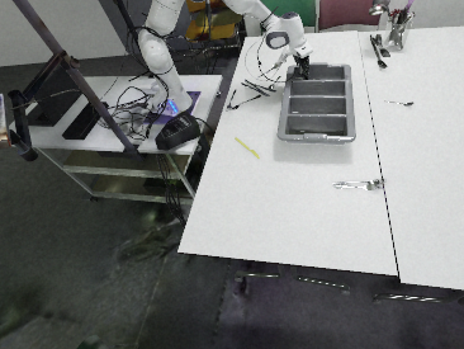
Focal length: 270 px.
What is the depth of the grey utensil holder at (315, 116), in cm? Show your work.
Physical size ≈ 32.3 cm
Opposite edges: (281, 102), (353, 104)
Apparent size = √((353 - 281)² + (104 - 102)²) = 72 px
Distance from the camera = focal length × physical size / apparent size = 270 × 32.3 / 72 = 121.1 cm
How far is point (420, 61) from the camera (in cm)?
147.0
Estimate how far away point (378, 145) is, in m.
1.159
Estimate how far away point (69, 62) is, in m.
0.942
